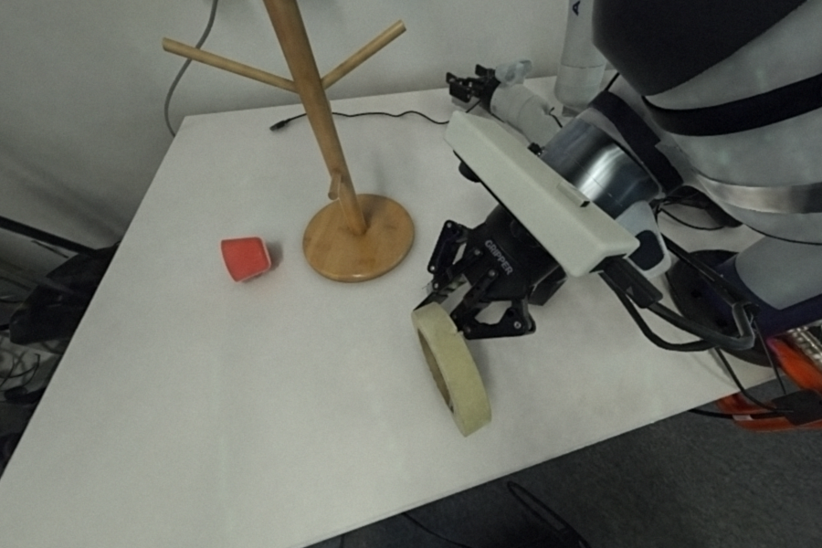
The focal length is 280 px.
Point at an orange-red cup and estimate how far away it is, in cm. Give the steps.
Pixel: (250, 259)
Edge pixels: (239, 238), (253, 275)
Size in the image = sqrt((253 - 239)^2 + (275 - 238)^2) = 40 px
True size ≈ 5.1 cm
Depth = focal length * true size / size in the image = 280 * 5.1 / 40 = 35.7 cm
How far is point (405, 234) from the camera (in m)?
0.412
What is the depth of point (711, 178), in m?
0.132
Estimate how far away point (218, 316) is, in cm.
34.8
